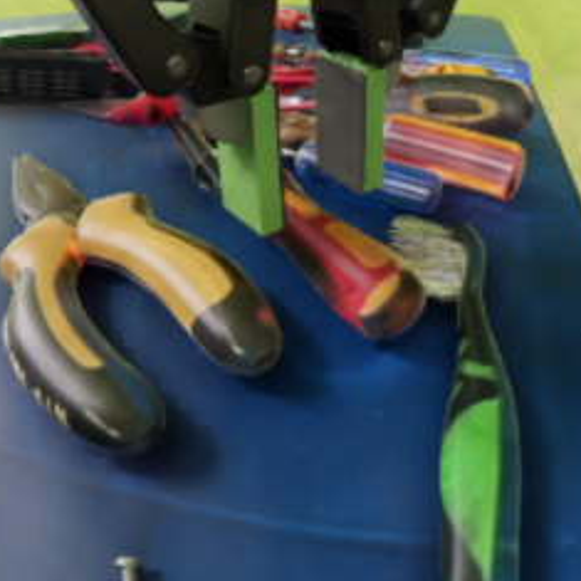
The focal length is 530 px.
The distance from the camera to the black vented box cover at pixel (58, 60) is 11.2in.
distance from the black vented box cover at pixel (58, 60) to the spot at (315, 236) is roughly 9.5in
Going straight from the spot at (396, 107) to the spot at (152, 233) covers 5.2in.
Out of the spot at (152, 233) and the spot at (124, 421), the one further from the camera is the spot at (152, 233).
From the lens, the spot at (196, 320) is about 5.2in away.
A straight line from the spot at (451, 107) to the spot at (344, 48) would be 3.5in long.
Looking through the camera, the spot at (451, 107) is about 8.5in away.
The distance between the camera and the spot at (344, 48) comes out to 5.8in.
